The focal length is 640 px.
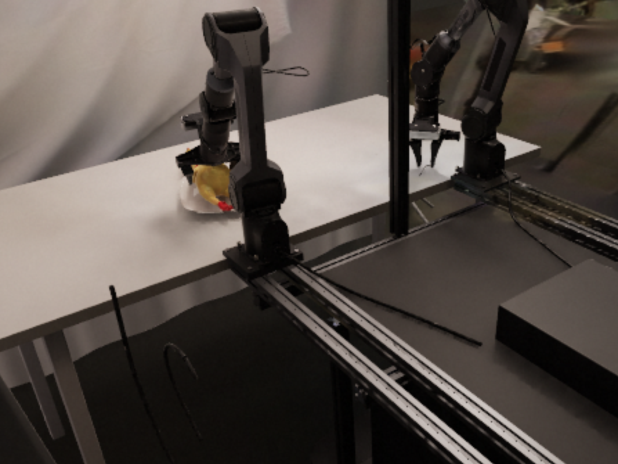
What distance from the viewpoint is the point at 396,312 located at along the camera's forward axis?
1.135m

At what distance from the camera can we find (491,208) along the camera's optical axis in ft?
4.805

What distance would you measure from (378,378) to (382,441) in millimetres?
433

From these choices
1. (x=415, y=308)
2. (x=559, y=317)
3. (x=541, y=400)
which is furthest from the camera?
(x=415, y=308)

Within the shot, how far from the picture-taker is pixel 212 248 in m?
1.326

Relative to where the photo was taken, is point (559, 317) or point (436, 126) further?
point (436, 126)

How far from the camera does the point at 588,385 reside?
896mm

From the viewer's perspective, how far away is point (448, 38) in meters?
1.446

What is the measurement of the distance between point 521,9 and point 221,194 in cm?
76.0

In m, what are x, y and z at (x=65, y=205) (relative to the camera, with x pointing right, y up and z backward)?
(-0.576, 0.059, -1.561)

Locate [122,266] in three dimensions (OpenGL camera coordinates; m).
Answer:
(-0.366, -0.070, -1.280)

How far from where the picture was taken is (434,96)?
5.038 feet

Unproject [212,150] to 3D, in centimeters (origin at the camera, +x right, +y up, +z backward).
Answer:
(-20.5, 17.2, -140.5)

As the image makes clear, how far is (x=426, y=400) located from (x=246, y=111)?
0.634m

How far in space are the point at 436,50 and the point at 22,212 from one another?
102.4cm

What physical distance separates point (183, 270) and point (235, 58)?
417mm

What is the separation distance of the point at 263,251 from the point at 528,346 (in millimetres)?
505

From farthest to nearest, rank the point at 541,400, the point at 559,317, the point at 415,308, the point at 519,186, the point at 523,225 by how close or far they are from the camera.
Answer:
1. the point at 519,186
2. the point at 523,225
3. the point at 415,308
4. the point at 559,317
5. the point at 541,400

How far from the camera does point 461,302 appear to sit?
3.758 ft

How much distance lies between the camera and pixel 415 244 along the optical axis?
4.411 feet

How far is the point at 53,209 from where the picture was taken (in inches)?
60.75

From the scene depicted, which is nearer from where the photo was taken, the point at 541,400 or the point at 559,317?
the point at 541,400
